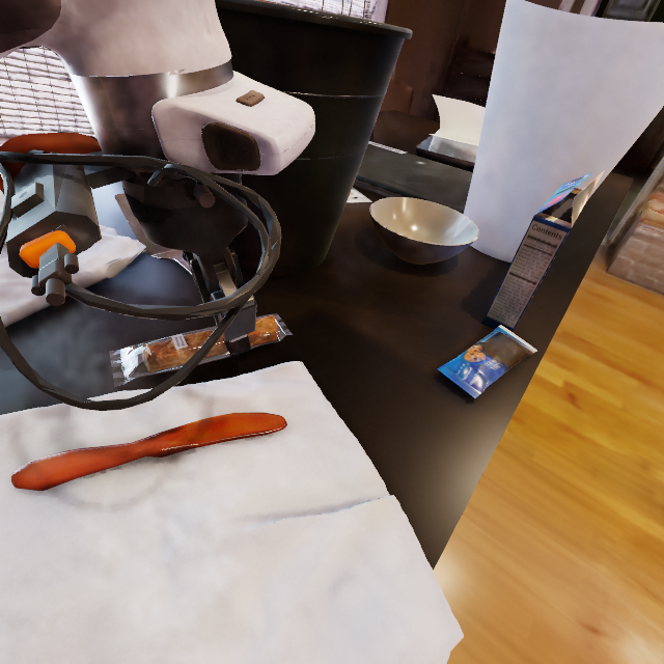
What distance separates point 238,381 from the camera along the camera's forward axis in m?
0.335

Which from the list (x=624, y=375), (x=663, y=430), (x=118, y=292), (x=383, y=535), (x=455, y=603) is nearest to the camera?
(x=383, y=535)

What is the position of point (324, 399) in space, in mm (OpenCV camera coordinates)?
(-7, 59, 327)

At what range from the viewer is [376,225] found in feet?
1.792

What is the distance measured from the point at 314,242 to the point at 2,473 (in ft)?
1.209

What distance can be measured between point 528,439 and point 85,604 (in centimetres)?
140.5

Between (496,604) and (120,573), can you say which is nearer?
(120,573)

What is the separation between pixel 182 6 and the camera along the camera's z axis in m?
0.179

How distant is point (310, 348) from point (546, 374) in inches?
60.09

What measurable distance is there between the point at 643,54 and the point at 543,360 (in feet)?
4.714

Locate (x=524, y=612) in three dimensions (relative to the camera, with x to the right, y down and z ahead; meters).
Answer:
(0.463, 0.676, 0.911)

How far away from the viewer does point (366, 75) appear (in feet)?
1.159

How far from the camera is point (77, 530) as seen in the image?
0.735ft

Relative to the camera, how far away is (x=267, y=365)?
0.376 metres

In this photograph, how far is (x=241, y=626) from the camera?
0.204m

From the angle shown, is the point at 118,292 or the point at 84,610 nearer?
the point at 84,610

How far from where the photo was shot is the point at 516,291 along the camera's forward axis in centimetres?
43.7
